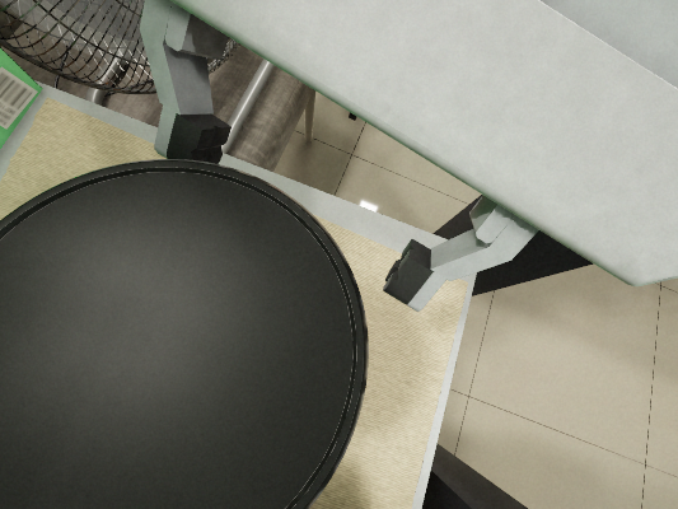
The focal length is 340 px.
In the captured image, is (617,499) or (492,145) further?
(617,499)

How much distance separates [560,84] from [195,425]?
11.2 centimetres

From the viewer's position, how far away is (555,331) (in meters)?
1.061

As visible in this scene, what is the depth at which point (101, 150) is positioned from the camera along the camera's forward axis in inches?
10.22

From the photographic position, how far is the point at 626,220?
0.080m

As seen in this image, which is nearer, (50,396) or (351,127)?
(50,396)

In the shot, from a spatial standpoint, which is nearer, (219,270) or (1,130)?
(219,270)

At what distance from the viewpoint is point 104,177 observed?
8.9 cm

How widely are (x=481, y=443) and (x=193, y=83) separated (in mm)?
1126

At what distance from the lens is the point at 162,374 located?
3.14 inches

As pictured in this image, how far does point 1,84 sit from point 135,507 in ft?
0.970

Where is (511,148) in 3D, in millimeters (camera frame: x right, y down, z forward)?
(42, -26, 80)

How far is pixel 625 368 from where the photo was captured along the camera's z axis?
1.058 metres

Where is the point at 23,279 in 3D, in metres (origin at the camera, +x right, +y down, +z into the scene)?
(-0.073, 0.006, 0.081)

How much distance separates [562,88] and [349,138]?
1134 mm

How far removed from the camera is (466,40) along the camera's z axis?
0.244 ft

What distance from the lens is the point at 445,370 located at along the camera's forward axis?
0.249 meters
